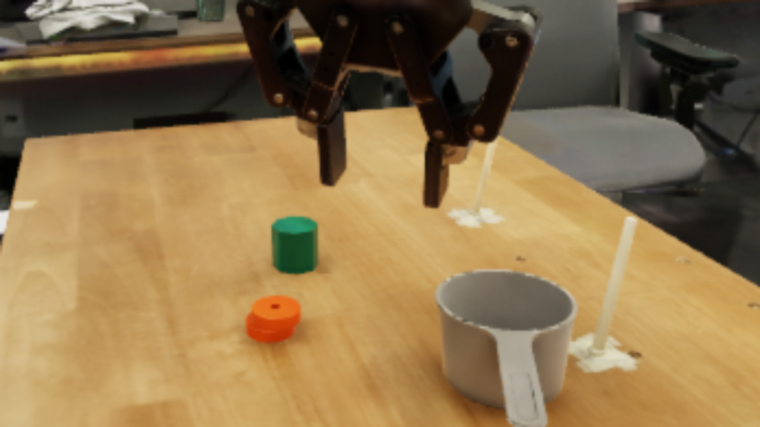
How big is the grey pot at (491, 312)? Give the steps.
Actual size ≈ 7.6 cm
Opposite edges: (440, 334), (567, 359)
Apparent size = √((567 - 440)² + (359 - 334)²) = 129 px
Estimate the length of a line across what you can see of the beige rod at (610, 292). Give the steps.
Actual size ≈ 10.0 cm
Opposite edges: (594, 356), (630, 216)
Apparent size = √((630 - 594)² + (356 - 216)²) = 145 px
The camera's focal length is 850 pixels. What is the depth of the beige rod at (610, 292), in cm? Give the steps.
Distance = focal length · actual size / apparent size = 850 · 10.0 / 145 = 58.6 cm
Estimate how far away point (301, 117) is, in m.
0.431
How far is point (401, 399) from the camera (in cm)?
54.2
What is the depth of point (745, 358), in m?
0.574
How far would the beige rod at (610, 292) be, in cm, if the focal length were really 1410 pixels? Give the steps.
Distance = focal length · actual size / apparent size = 1410 · 10.0 / 145 = 97.2 cm
